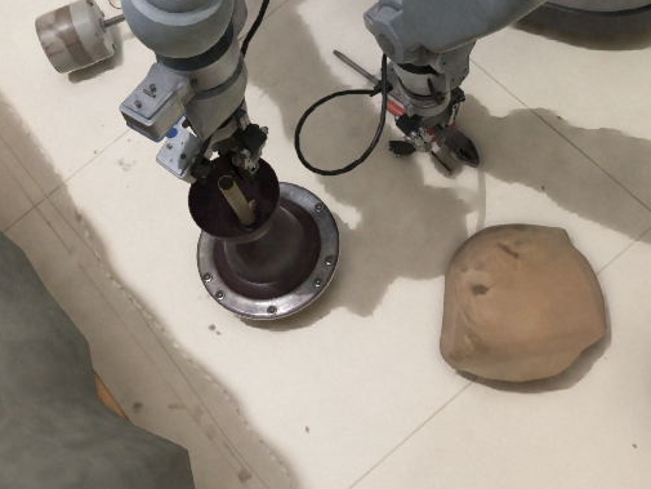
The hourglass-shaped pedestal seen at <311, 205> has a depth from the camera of 45 in.
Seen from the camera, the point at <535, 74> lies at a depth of 48 in.
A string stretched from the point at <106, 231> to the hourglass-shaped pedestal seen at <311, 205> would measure 13 in.
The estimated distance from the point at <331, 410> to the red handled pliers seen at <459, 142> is 16 in.
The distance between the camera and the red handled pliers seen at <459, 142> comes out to 46 in.
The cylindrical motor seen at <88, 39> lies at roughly 50 in from the camera.
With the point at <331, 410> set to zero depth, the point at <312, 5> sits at 9 in.
